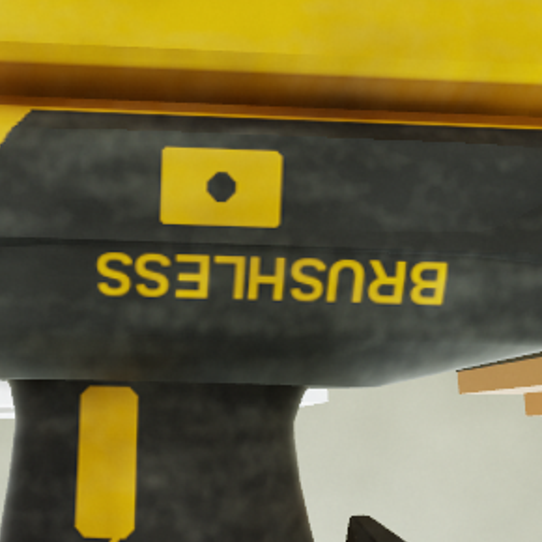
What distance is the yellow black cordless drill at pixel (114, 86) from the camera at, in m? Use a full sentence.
The range from the camera to the yellow black cordless drill at pixel (114, 86) is 0.083 m.
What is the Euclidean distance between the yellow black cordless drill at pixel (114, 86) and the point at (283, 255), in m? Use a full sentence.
Going straight from the yellow black cordless drill at pixel (114, 86) to the point at (283, 255) covers 0.027 m.
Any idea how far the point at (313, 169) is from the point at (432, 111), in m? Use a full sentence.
The direct distance between the point at (313, 169) and the point at (432, 111) works out to 0.018 m.
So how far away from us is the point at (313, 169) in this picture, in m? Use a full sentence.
The depth of the point at (313, 169) is 0.084 m.
